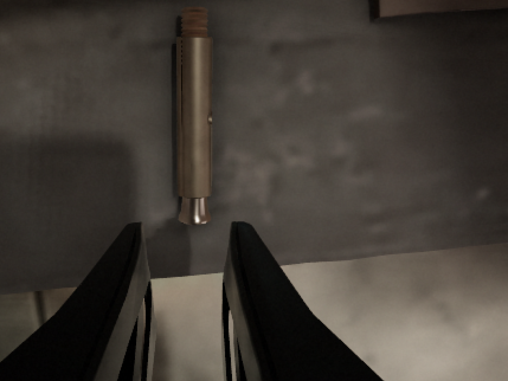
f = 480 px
> gripper to point (53,141): go left or go right?
left
> Estimate how far from the lens the bolt is. In cm, please. Leave out the unit.
12.9
> Need depth of point (53,141) from the camera. In cm, please. Leave out the unit.
13.9
> L/R offset to the bolt from the tips (cm)? Leave out the unit. Positive means left.
-0.3
